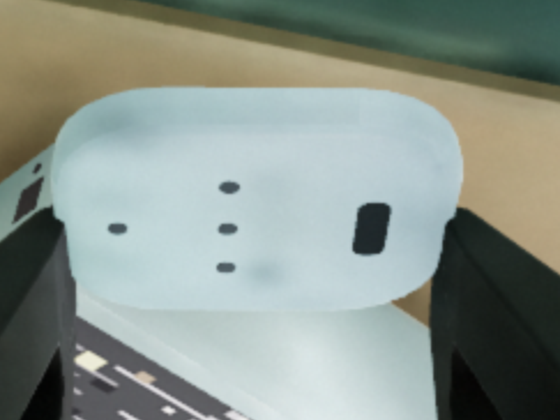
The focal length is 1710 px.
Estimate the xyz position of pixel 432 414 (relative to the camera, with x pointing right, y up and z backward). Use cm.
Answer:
(2.1, -2.8, -23.9)

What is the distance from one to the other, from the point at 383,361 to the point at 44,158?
0.177ft

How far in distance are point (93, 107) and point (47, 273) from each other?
0.049 ft

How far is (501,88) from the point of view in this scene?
221mm

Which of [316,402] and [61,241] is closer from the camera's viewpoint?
[61,241]

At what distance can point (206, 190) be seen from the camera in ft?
0.493

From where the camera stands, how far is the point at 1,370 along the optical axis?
122 mm

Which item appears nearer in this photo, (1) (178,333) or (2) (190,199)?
(2) (190,199)

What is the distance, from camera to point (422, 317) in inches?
10.65

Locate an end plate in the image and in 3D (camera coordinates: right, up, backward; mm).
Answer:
[167, 213], at (-10, 0, -153)

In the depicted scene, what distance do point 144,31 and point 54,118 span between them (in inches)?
0.88

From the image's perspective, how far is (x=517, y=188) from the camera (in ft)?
0.787

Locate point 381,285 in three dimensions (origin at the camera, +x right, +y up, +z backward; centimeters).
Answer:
(1.0, -0.7, -16.5)

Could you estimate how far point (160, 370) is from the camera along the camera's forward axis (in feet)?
0.699

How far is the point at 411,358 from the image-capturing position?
24.1 cm

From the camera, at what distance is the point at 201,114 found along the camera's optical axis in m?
0.143
